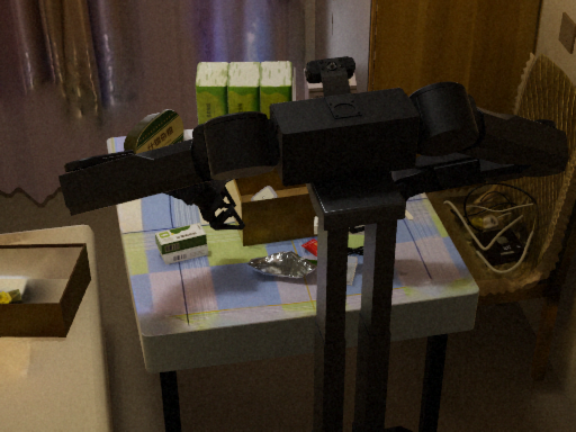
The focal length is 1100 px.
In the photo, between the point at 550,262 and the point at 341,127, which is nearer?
the point at 341,127

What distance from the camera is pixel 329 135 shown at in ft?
6.590

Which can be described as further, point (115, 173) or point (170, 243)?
point (170, 243)

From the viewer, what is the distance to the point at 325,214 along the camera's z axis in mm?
1990

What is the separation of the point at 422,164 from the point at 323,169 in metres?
0.474

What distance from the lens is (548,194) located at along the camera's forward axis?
10.039 ft

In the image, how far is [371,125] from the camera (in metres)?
2.017

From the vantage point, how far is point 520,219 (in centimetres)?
325.1

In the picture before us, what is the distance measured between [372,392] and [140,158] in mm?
697

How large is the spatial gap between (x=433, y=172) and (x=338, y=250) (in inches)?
19.49

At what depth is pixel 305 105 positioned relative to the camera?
2.063 metres

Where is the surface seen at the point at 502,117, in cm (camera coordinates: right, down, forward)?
(43.1, -19.8, 221.9)

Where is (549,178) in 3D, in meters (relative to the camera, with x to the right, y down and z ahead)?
(0.724, -0.104, 3.056)

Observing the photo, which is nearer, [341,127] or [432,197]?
[341,127]

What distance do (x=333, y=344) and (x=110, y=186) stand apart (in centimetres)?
54.1

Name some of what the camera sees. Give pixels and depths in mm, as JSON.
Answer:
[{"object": "silver green foil bag", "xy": [281, 263], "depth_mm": 2622}, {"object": "green white spray carton", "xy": [164, 242], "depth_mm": 2661}]

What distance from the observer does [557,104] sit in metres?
3.025

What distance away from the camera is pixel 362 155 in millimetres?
2054
